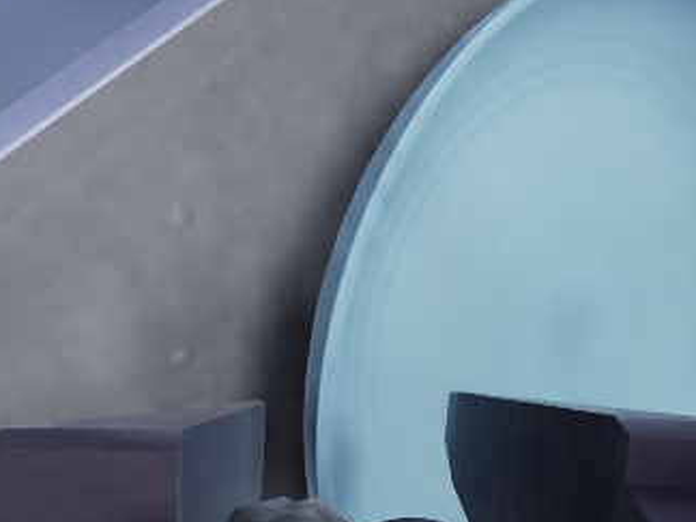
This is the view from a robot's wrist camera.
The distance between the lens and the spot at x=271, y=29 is 0.197 m.
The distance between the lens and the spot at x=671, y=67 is 0.265 m.
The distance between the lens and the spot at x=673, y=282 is 0.289 m.
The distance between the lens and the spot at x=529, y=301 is 0.253 m.
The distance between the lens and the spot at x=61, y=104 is 0.175 m.
